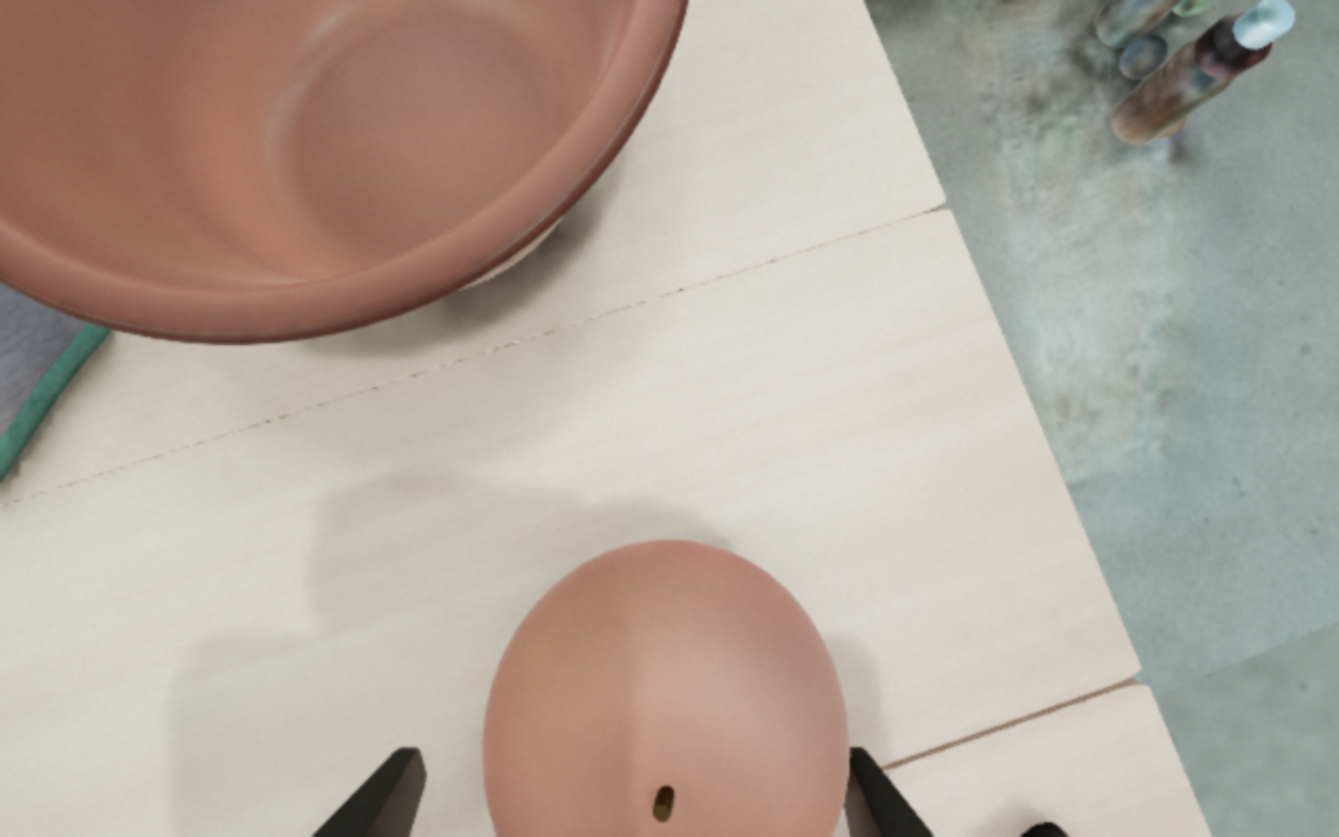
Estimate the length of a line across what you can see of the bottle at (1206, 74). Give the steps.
Actual size ~ 6.5 cm
Edges: (1183, 46), (1220, 91)
Size in pixels = sqrt((1220 - 1183)**2 + (91 - 46)**2) = 58 px
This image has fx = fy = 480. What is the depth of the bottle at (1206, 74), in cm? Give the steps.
Distance from the camera = focal length * actual size / size in pixels = 480 * 6.5 / 58 = 53.8 cm
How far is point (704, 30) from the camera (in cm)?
15.6
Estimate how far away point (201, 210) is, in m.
0.121
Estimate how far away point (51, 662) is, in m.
0.138
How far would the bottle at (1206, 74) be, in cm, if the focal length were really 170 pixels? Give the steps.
Distance from the camera = focal length * actual size / size in pixels = 170 * 6.5 / 58 = 19.1 cm
